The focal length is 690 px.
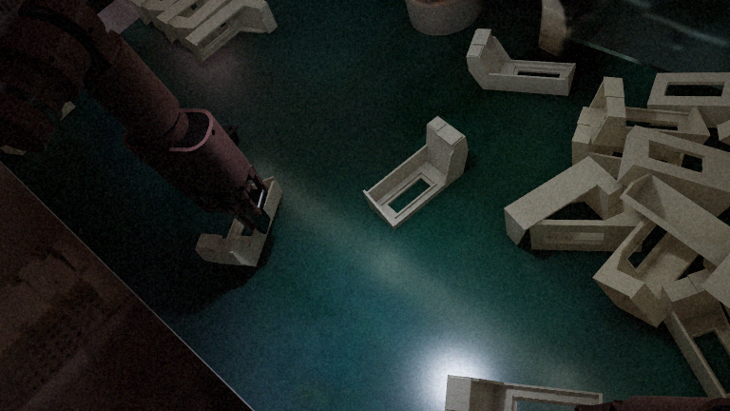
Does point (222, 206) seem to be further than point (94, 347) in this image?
No

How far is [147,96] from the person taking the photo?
0.54 meters

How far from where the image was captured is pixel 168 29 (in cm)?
102.1

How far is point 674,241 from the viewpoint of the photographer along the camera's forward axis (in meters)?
0.65

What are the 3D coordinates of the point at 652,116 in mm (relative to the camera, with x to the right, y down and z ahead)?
(298, -92, 714)

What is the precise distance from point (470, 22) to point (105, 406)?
769 mm

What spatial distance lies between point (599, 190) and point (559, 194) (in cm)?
4.0

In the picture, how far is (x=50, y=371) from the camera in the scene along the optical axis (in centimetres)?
128.3

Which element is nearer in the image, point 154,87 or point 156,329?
point 154,87

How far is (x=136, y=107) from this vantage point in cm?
54.3

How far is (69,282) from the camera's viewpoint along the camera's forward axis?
1.36 m

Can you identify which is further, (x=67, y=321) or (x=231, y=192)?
(x=67, y=321)

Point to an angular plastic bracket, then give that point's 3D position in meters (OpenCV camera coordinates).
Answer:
(620,280), at (0.224, 0.065, 0.603)

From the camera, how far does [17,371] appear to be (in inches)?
51.26

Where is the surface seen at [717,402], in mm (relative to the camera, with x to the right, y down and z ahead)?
(179, 100, 350)

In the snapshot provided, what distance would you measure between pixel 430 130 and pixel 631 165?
0.22 meters

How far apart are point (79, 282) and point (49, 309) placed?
0.07 metres

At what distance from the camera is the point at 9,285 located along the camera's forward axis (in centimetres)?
136.8
